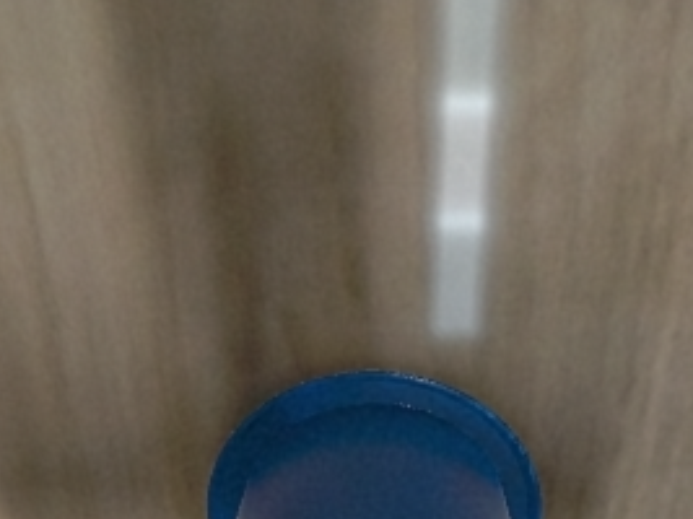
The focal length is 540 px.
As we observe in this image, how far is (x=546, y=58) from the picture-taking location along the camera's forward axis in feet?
0.32

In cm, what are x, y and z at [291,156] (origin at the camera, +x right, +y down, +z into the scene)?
(-1.0, -1.9, 10.6)

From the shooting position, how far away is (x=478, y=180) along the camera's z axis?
10.5 cm

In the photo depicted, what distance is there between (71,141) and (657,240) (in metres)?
0.12

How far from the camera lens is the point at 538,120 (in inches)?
3.99

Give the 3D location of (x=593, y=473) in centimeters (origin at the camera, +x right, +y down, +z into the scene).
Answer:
(5.8, 5.1, 12.2)

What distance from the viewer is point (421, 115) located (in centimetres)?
10.3

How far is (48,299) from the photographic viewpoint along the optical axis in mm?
118

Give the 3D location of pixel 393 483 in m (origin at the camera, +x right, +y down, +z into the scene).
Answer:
(0.009, 0.040, 0.093)

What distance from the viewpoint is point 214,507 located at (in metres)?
0.13

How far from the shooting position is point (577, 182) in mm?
104

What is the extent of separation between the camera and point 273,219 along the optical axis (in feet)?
0.36

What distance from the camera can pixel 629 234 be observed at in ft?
0.35
